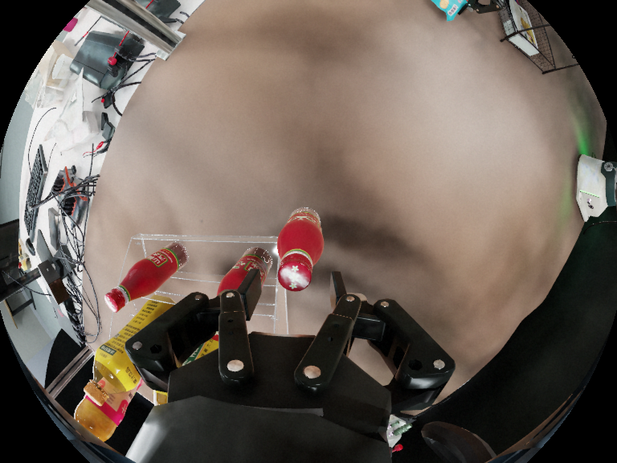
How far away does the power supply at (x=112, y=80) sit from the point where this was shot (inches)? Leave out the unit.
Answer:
9.9
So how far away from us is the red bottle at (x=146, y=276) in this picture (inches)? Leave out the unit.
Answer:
9.6
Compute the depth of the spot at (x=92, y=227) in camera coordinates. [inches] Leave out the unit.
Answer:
14.2
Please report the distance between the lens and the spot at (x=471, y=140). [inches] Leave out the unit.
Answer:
11.6
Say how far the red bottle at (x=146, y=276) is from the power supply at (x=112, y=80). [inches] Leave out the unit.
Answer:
16.8
